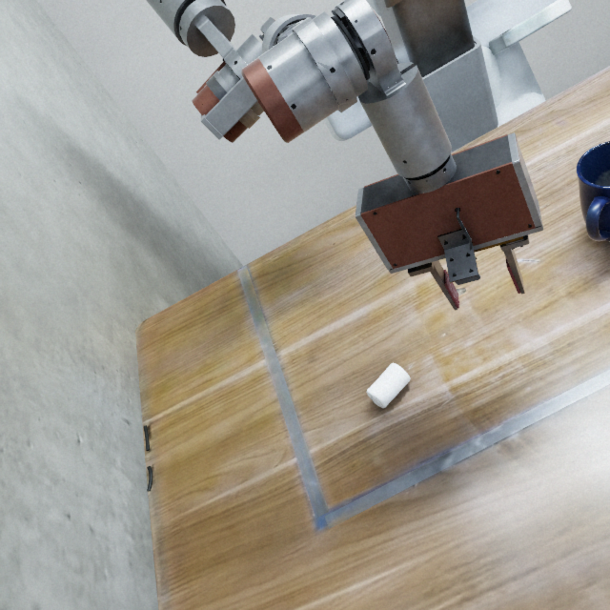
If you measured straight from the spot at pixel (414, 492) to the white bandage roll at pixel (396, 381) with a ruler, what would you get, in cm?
13.3cm

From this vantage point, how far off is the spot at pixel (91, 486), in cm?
72.2cm

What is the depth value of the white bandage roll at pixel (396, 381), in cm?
73.6cm

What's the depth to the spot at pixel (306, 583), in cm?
66.4cm

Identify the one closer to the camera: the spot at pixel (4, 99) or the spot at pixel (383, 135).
The spot at pixel (383, 135)

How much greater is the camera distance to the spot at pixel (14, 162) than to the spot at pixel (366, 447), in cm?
21.0cm

